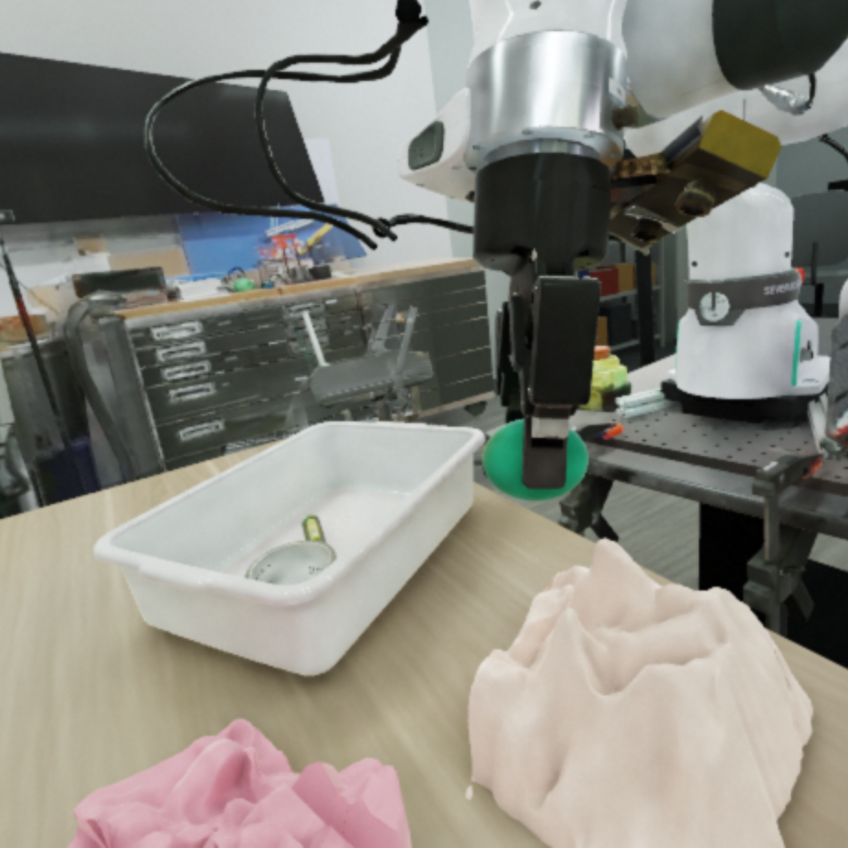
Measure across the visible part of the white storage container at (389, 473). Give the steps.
Actual span ~ 34.5 cm
Edges: (164, 628), (472, 467)
Apparent span = sqrt((472 - 164)**2 + (628 - 467)**2) = 348 px
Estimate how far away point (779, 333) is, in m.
0.62
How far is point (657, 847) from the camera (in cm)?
27.7
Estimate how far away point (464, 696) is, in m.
0.41
